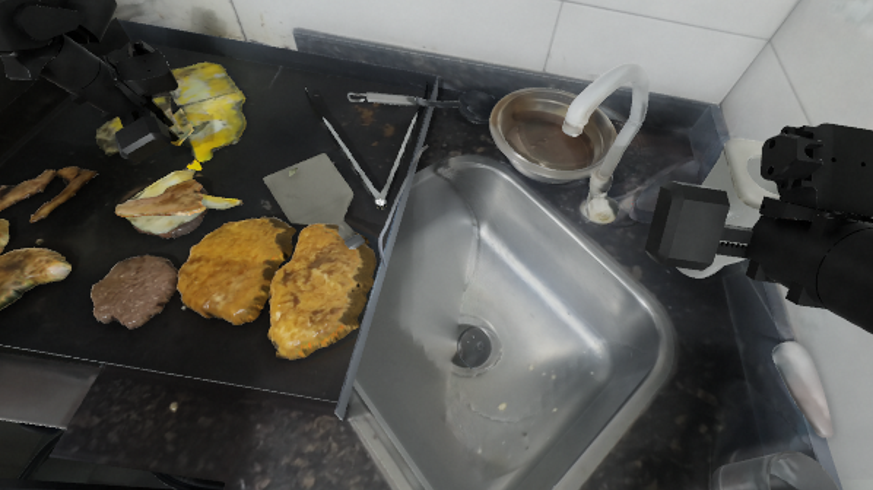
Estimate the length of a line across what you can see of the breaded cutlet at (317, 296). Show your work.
Physical size ≈ 16.8 cm
Opposite edges: (296, 358), (339, 235)
Size in the image = √((339 - 296)² + (358 - 235)²) = 130 px
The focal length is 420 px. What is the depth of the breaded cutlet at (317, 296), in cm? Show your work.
Depth = focal length · physical size / size in the image = 420 · 16.8 / 130 = 54.3 cm
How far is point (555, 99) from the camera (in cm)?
81.8
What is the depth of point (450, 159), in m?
0.77
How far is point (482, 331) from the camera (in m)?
0.79
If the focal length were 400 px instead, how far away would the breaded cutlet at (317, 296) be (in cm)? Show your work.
Depth = focal length · physical size / size in the image = 400 · 16.8 / 130 = 51.7 cm
